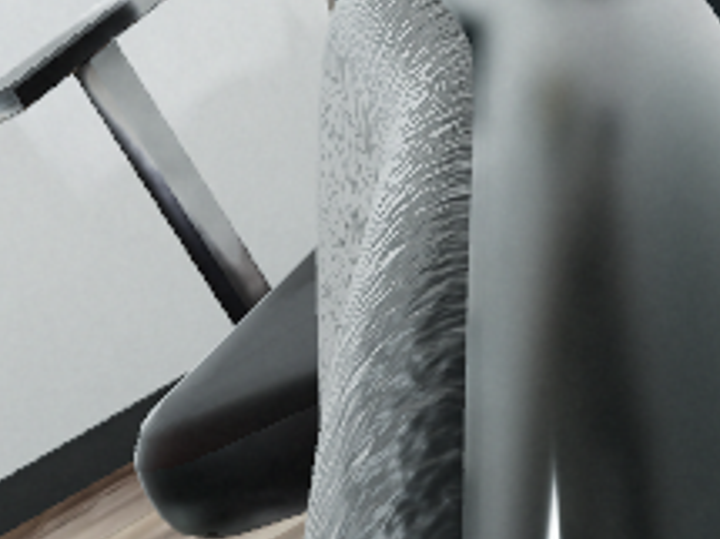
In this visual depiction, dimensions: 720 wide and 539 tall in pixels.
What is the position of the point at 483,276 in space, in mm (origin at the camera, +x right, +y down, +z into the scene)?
(6, 0, 133)

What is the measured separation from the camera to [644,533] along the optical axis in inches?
4.05

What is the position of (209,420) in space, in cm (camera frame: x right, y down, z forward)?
(-10.4, 10.5, 181.1)

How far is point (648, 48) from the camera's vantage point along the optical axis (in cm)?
15.1

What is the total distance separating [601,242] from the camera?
4.87 inches

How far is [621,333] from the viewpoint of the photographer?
11.5cm

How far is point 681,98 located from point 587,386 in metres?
0.032

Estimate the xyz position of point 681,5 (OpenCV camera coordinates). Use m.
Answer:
(0.021, -0.018, 0.173)

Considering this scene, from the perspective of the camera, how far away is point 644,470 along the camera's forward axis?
4.18 inches

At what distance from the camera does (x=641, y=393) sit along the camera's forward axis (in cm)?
11.1

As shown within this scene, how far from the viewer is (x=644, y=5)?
16.6 centimetres

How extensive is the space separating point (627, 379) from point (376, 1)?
0.167 m

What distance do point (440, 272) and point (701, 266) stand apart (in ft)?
0.094

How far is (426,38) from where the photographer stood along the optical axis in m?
0.235

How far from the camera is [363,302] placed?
0.152 m

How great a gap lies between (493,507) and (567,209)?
22 millimetres
